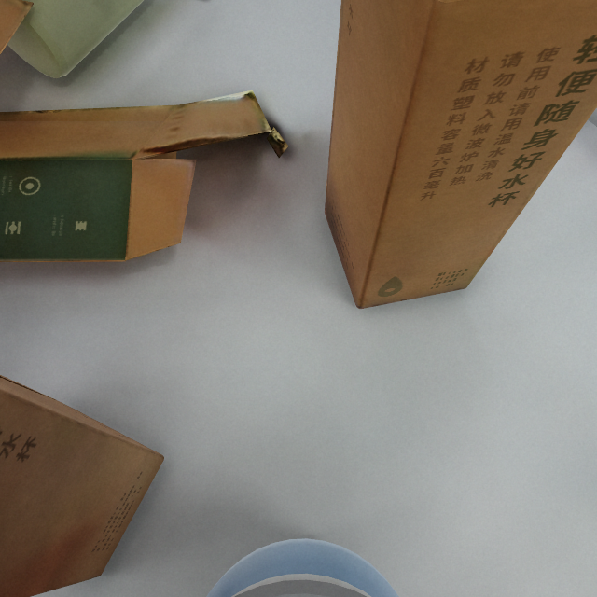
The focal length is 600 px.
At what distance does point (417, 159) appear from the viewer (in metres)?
0.188

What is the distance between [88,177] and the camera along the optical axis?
0.307 meters

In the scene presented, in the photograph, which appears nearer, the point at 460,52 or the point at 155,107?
the point at 460,52

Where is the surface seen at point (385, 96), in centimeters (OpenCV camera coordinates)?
(2.6, -6.1, 18.1)

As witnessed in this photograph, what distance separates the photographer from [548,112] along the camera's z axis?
0.177 metres

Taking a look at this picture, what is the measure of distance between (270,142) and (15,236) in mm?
145

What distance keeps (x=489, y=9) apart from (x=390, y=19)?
36mm

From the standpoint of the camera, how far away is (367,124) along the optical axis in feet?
0.685

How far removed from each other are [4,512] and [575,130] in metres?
0.201

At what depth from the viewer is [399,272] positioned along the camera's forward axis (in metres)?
0.280

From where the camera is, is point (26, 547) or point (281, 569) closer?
point (281, 569)

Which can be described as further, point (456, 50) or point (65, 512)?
point (65, 512)

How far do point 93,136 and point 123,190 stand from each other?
50mm

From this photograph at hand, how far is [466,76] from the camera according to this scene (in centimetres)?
15.4

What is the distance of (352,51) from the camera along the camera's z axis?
0.687 ft

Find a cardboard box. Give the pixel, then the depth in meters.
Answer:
[89,210], 0.302 meters

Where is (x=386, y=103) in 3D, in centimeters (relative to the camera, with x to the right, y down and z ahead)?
(2.7, -5.9, 18.2)

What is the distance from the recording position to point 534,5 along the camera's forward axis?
0.135m
